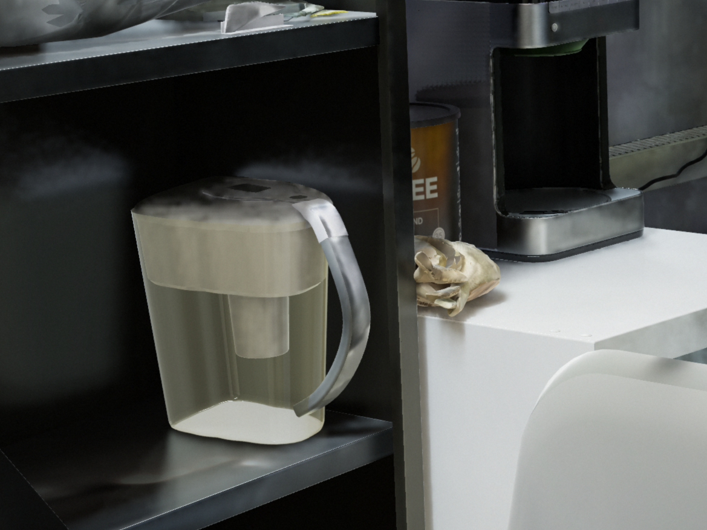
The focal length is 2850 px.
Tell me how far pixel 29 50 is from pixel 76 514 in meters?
0.421

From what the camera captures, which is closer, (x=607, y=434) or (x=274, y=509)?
(x=607, y=434)

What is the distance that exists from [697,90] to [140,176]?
3.629 ft

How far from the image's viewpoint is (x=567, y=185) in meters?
3.155

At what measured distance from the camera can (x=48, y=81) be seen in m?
2.362

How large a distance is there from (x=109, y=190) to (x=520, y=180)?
52.8 cm

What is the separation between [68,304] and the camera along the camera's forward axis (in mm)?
2824

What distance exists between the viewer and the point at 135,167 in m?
2.873

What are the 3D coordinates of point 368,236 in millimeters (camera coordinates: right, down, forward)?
(14, -28, 2759)

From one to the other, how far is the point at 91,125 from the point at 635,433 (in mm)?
1377

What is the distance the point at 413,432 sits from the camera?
2748 mm

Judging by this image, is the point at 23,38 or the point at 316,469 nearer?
the point at 23,38

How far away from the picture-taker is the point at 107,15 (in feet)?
8.120

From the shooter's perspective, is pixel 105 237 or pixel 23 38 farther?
pixel 105 237

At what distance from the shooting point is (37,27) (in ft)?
7.942

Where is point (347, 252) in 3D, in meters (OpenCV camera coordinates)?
(-0.006, -0.011, 2.650)

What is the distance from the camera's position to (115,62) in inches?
95.18
